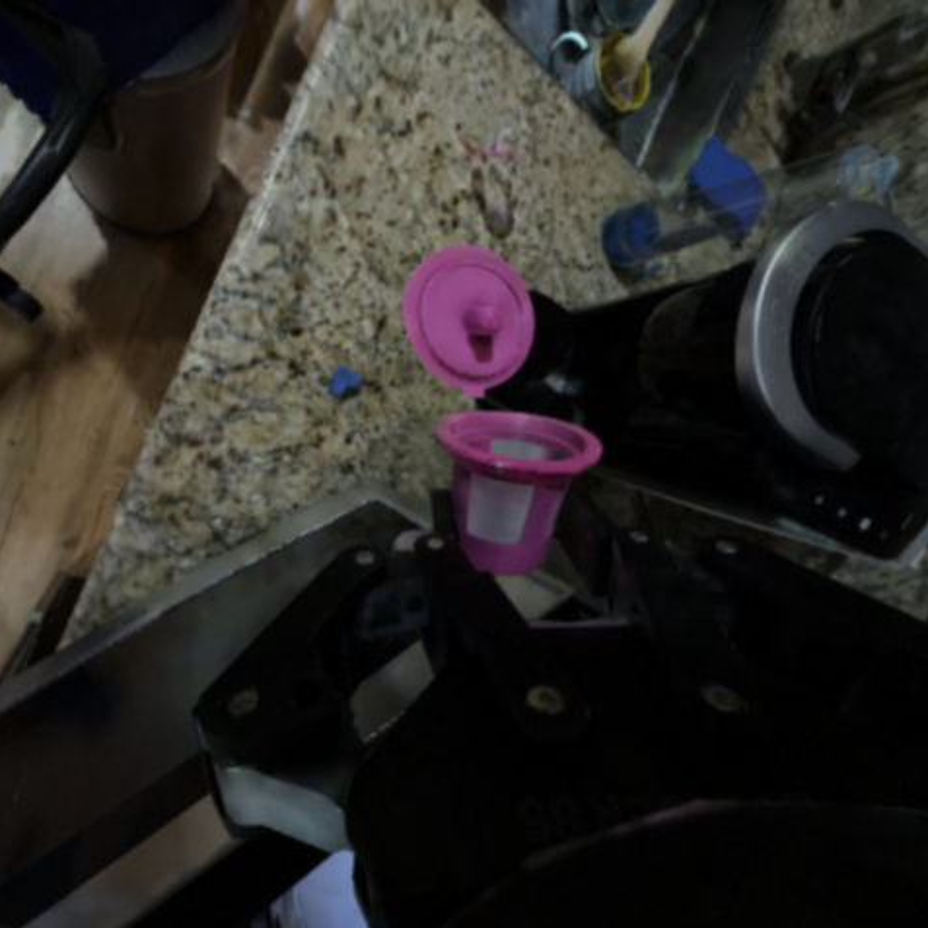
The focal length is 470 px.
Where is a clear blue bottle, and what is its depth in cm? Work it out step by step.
Pixel: (705, 216)
Endpoints: (723, 185), (738, 231)
Apparent span = sqrt((738 - 723)**2 + (231 - 185)**2) = 48 px
True span ~ 4.3 cm
Depth = focal length * true span / apparent span = 470 * 4.3 / 48 = 42.1 cm
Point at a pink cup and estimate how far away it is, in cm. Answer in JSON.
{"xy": [512, 514], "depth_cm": 14.4}
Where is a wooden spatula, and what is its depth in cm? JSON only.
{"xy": [633, 57], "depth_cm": 57.6}
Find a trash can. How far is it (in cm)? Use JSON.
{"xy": [158, 115], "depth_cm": 58.2}
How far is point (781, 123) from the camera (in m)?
0.631
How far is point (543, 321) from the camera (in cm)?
48.6
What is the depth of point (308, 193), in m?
0.403
